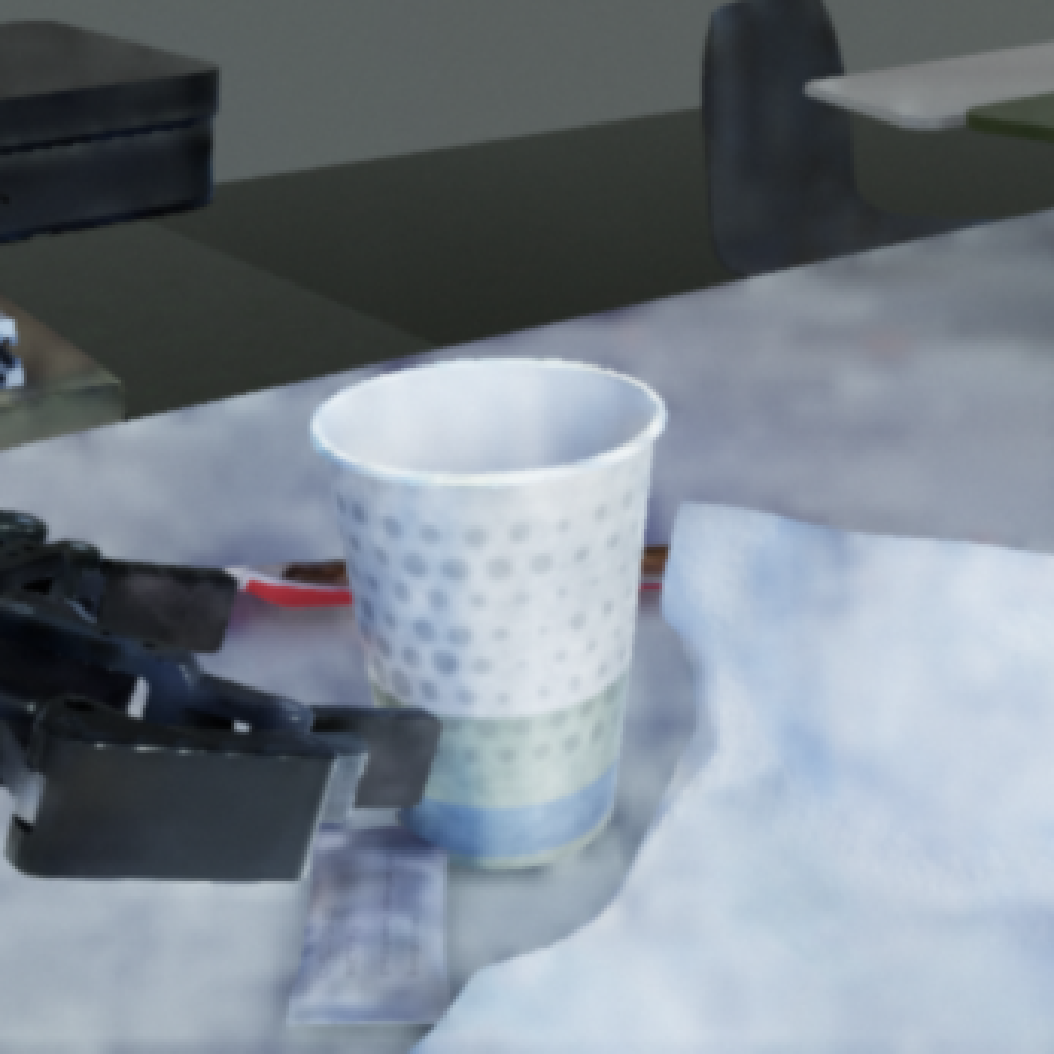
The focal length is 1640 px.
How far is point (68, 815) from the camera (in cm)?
28.7
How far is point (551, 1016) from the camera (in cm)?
36.0
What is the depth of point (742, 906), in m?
0.398
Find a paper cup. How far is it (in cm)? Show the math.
Pixel: (523, 457)
Edges: (487, 359), (487, 868)
Apparent span = 868 − 359 = 509 px
True span ≈ 13.5 cm
Depth = focal length × true span ÷ apparent span = 1640 × 13.5 ÷ 509 = 43.5 cm
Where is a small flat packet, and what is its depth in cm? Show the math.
Pixel: (341, 976)
Edges: (307, 924), (442, 924)
Apparent span = 442 − 307 = 135 px
True span ≈ 3.3 cm
Depth = focal length × true span ÷ apparent span = 1640 × 3.3 ÷ 135 = 40.1 cm
